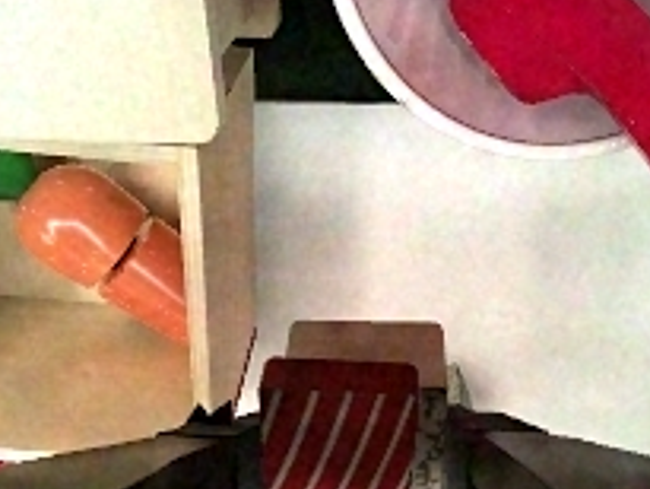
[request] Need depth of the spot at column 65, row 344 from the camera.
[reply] 29.3 cm
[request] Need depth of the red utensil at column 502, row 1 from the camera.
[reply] 19.6 cm
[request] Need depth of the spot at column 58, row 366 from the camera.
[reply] 28.1 cm
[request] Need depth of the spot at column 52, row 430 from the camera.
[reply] 25.2 cm
